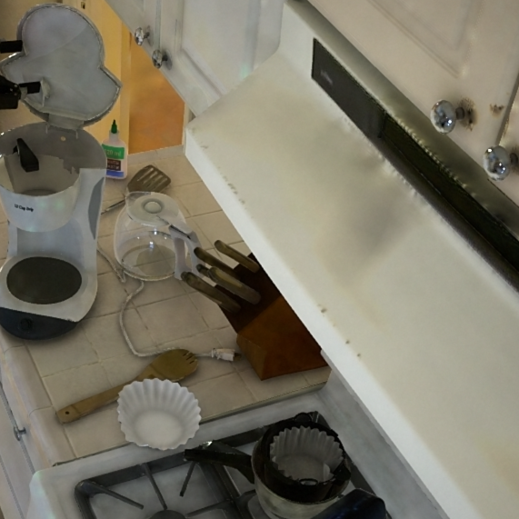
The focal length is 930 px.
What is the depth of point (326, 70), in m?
1.06
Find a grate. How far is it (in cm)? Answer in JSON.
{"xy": [243, 502], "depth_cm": 150.1}
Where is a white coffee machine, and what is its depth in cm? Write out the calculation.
Pixel: (69, 195)
Edge pixels: (26, 339), (69, 5)
Size in pixels = sqrt((69 - 26)**2 + (339 - 5)**2) = 337 px
True size ~ 58.8 cm
Depth = focal length * true size / size in pixels = 930 * 58.8 / 337 = 162.3 cm
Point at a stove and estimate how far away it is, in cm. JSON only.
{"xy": [163, 464], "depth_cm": 154.7}
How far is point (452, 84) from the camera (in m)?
0.88
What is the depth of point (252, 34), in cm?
123.2
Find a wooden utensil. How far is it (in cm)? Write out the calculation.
Pixel: (179, 360)
Edge pixels: (55, 413), (196, 357)
Size in pixels = sqrt((196 - 55)**2 + (413 - 357)**2) = 152 px
True size ~ 27.9 cm
Depth = focal length * true size / size in pixels = 930 * 27.9 / 152 = 170.7 cm
